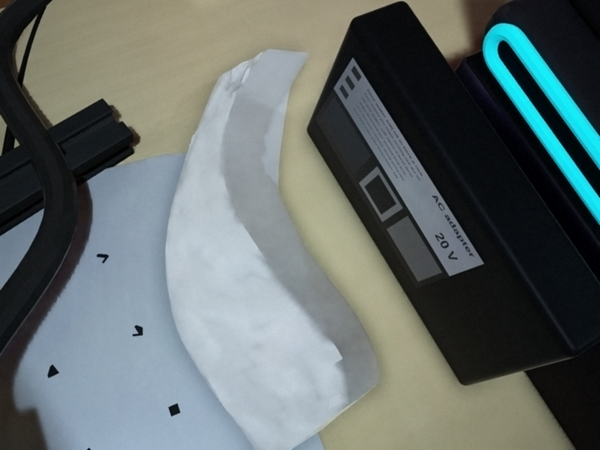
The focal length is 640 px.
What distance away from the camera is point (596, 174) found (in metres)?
0.242

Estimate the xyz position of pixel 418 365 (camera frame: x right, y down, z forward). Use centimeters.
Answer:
(6.0, 7.1, 32.1)

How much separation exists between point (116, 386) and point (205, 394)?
0.132 ft

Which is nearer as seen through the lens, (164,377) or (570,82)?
(570,82)

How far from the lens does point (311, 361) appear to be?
0.264m

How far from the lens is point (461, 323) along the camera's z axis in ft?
0.956

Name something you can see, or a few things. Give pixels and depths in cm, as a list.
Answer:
- white curved sheet (223, 218): 28.8 cm
- power adapter (486, 284): 26.0 cm

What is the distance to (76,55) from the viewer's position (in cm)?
34.5

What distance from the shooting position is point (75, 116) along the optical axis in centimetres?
31.0

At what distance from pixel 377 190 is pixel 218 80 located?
0.335 ft

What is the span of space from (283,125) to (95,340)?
150 mm

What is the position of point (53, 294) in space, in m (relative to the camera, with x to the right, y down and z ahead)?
(-0.114, 0.032, 0.295)

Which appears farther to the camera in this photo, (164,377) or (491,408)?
(491,408)

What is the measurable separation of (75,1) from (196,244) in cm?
17.2

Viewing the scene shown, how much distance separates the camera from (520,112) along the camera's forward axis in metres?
0.260

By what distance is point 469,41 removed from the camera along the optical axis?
0.402 metres

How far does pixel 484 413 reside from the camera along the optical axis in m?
0.319

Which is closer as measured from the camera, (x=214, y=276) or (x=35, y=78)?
(x=214, y=276)
